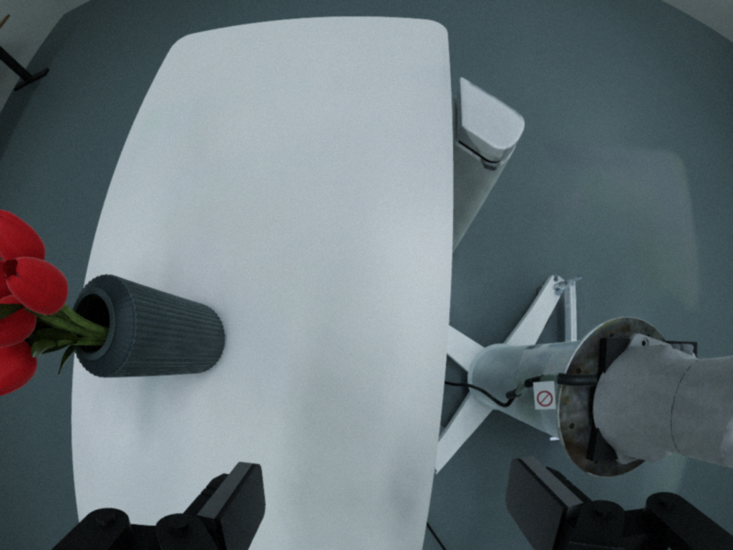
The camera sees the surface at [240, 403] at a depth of 411 mm.
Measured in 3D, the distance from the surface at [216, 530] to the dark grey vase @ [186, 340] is 308 mm.
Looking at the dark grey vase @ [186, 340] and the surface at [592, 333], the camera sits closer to the dark grey vase @ [186, 340].
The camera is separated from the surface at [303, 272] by 444 mm.
